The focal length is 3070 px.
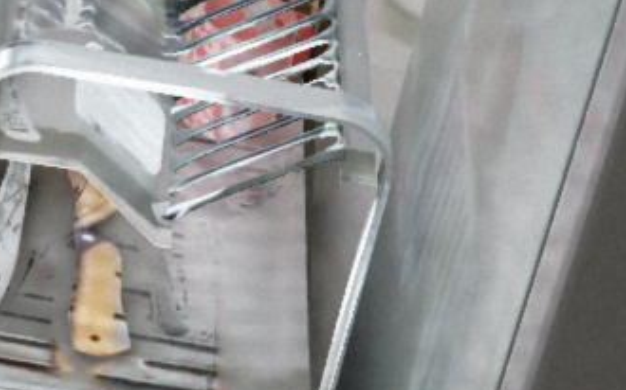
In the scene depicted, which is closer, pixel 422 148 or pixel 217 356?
pixel 217 356

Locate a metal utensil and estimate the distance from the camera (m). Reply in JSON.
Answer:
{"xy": [4, 250], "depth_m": 2.070}

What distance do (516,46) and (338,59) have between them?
127 millimetres

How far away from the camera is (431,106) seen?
2233mm

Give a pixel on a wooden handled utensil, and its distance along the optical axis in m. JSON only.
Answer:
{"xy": [93, 283], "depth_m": 2.064}

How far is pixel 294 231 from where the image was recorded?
84.90 inches

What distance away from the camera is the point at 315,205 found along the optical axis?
8.264 feet

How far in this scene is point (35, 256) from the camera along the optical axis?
207.9 centimetres

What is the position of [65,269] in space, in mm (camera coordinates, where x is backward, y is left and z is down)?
(-2075, 168, 51)

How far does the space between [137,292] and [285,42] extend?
0.245m

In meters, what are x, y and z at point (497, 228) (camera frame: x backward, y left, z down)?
(-1.852, -0.111, 0.020)

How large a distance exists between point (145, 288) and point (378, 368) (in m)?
0.256

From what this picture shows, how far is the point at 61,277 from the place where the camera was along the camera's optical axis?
2.067 meters

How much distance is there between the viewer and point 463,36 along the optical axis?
2.135 m

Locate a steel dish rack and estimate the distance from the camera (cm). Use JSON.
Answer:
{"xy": [249, 351], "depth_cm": 204.6}

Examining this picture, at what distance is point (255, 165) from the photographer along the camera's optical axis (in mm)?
2227

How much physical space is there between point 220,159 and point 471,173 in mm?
287

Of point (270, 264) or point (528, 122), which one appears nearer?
point (528, 122)

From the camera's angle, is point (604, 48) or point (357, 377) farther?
point (357, 377)

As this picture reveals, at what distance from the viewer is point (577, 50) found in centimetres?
169.5
